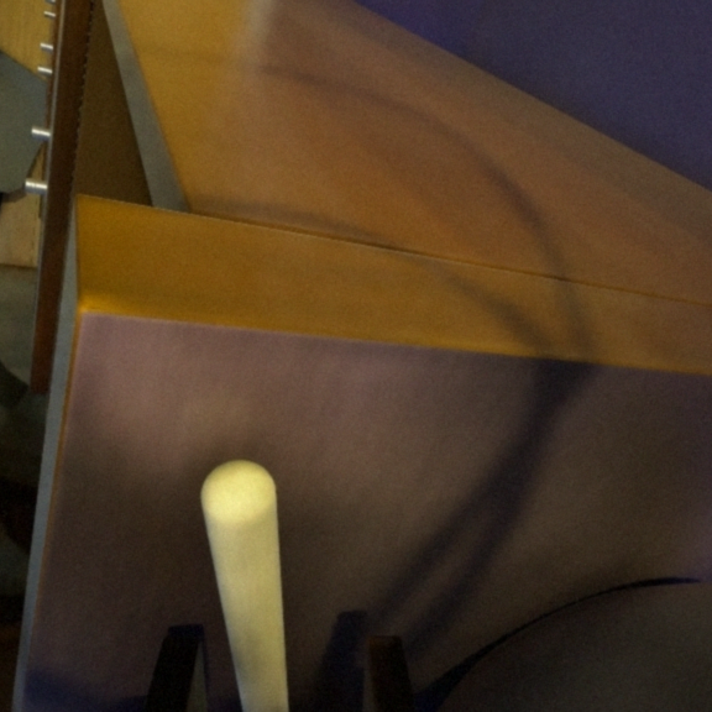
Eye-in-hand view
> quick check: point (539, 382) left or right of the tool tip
right
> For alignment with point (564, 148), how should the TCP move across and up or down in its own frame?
14.6 cm to the right, 9.2 cm up
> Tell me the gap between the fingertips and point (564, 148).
about 31.4 cm
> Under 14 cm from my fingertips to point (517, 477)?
yep
